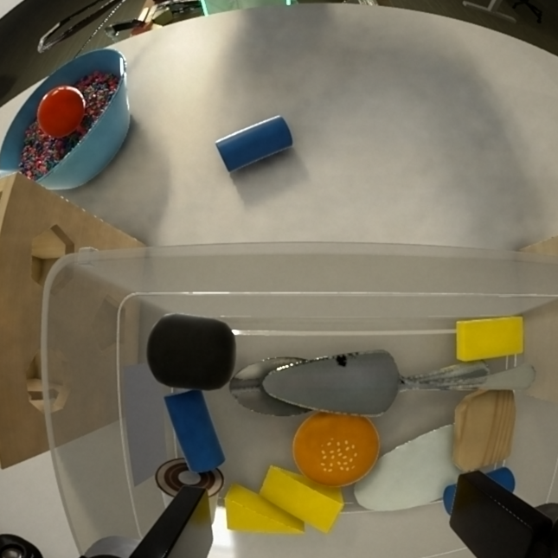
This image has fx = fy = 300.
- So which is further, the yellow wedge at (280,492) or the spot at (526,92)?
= spot at (526,92)
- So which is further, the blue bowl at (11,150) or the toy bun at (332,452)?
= blue bowl
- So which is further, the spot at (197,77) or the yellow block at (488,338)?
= spot at (197,77)
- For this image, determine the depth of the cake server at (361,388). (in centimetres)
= 18.3
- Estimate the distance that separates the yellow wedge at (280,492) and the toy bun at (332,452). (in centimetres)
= 5.5
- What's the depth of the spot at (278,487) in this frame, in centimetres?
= 18.1
